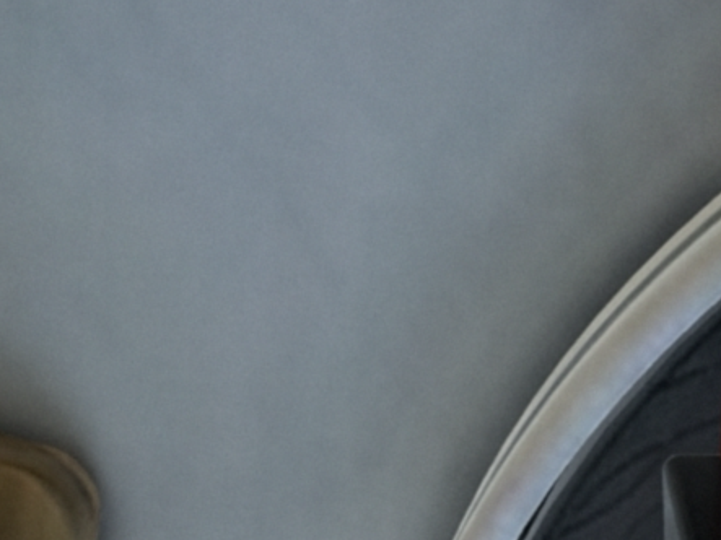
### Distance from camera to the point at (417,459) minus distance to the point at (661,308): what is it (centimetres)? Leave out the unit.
6.3

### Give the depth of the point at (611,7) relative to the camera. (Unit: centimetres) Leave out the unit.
25.1

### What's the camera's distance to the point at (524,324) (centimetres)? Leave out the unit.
27.6

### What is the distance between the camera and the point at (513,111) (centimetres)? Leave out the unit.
26.3

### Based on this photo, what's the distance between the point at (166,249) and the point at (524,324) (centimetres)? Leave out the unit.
7.7

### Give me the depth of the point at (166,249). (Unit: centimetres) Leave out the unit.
29.4

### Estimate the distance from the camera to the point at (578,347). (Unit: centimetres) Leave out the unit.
25.7

